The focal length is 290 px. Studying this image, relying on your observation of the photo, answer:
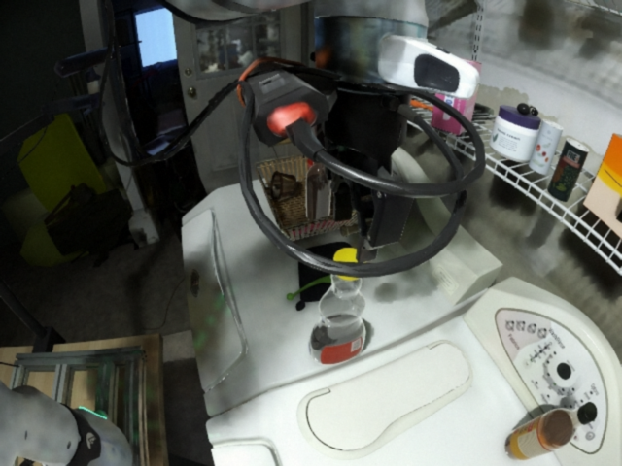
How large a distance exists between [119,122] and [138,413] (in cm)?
169.8

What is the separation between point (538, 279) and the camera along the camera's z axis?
67.2 centimetres

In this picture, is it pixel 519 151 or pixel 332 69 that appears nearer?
pixel 332 69

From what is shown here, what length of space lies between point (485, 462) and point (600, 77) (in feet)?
2.646

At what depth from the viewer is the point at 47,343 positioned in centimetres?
50.9

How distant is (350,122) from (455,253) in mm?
496

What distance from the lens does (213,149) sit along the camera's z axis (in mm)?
1972

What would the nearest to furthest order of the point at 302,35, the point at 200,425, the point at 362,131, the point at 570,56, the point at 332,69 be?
the point at 332,69
the point at 362,131
the point at 570,56
the point at 200,425
the point at 302,35

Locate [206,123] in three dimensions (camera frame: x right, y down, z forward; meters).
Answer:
(-0.723, -0.757, 1.836)

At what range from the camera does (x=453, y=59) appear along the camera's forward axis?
0.493ft

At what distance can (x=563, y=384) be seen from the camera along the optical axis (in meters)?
0.319

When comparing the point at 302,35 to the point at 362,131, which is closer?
the point at 362,131

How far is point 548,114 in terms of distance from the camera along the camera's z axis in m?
0.518

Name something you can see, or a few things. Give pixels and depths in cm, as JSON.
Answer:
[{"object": "detergent dispenser lid", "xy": [365, 413], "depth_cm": 39.6}, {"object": "basket", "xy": [283, 222], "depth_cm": 78.1}, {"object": "bottle", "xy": [549, 427], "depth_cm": 24.0}]

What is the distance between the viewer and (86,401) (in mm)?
445

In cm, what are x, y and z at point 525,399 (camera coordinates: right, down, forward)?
(39.5, 30.8, 37.3)

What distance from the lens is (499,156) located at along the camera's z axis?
2.345 ft

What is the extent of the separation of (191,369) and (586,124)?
1832mm
